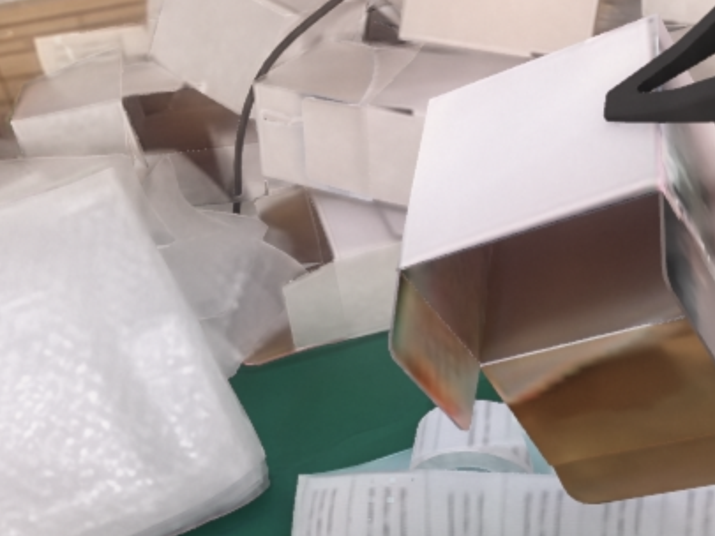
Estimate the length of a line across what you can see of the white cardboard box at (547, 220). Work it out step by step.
True span ≈ 19.9 cm
Endpoints: (510, 68), (617, 500)
Span in the image = √((617 − 510)² + (500 − 68)²) = 445 px
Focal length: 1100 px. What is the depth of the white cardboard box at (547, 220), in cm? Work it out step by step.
Distance = focal length × true span ÷ span in the image = 1100 × 19.9 ÷ 445 = 49.2 cm
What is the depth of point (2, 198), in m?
0.802
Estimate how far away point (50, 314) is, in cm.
71.4
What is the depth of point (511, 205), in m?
0.417
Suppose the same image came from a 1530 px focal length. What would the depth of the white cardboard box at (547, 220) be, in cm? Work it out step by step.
Distance = focal length × true span ÷ span in the image = 1530 × 19.9 ÷ 445 = 68.4 cm
